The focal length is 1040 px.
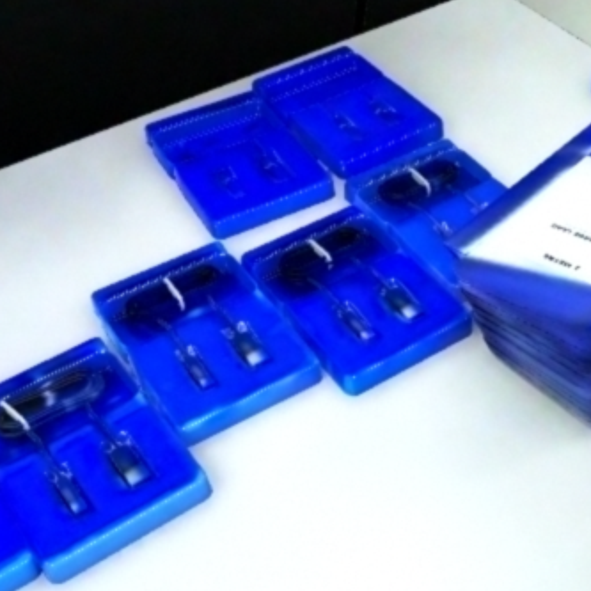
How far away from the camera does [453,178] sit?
0.79 meters

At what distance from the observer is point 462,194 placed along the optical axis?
0.78 meters

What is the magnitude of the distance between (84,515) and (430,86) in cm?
49.2

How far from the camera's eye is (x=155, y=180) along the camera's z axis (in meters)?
0.84

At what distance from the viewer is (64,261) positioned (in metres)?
0.78

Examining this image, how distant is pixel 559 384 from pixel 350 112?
339 mm

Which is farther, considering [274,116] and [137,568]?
[274,116]

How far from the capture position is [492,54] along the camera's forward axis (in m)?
0.94

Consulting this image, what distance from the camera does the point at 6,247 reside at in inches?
31.44

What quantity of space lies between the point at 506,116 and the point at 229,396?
0.37 meters

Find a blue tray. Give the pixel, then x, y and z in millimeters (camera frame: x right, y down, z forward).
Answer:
[261, 187], at (-24, -82, 798)

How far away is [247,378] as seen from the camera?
66.0cm

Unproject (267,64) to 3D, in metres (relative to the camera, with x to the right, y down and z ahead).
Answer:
(-0.059, -0.508, 2.334)

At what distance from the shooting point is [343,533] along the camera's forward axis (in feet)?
1.94

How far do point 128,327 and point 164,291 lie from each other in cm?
3.4

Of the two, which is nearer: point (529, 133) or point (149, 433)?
point (149, 433)

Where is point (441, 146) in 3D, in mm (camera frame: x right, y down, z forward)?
(115, -118, 816)
